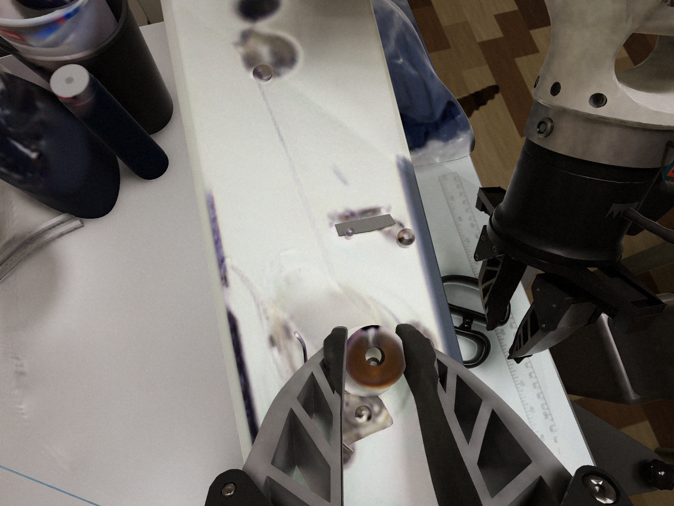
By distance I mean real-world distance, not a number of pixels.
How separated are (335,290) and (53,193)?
33.2cm

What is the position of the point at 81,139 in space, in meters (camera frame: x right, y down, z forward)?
(-0.245, -0.109, 0.356)

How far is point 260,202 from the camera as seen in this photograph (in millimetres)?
164

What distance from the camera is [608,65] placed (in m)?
0.165

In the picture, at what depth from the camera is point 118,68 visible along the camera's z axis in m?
0.323

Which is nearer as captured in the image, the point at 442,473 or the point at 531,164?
the point at 442,473

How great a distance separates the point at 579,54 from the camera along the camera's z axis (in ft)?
0.563

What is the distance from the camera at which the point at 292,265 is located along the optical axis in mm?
156

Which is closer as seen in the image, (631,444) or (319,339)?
(319,339)

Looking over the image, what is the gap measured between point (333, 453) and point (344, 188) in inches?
4.45

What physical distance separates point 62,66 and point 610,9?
0.359m

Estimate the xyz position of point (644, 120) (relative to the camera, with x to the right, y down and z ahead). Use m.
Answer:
(0.140, -0.060, 0.169)

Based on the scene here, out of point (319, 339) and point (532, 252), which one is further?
point (532, 252)

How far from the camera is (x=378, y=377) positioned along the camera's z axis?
0.398ft

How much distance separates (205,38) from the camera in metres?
0.186

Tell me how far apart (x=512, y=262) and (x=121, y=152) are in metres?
0.365

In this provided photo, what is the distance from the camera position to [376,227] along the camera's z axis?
160 mm
